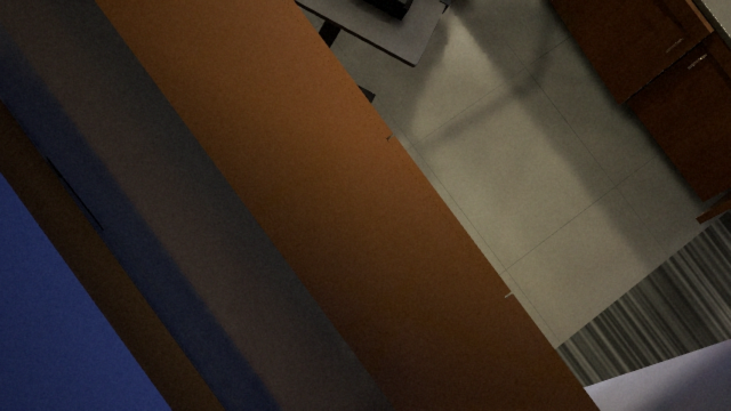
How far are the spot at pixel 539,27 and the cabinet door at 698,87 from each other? Approximately 0.8m.
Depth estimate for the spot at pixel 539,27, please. Approximately 5.6m.
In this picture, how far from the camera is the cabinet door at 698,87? Approximately 5.0m.
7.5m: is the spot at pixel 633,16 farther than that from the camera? Nope.
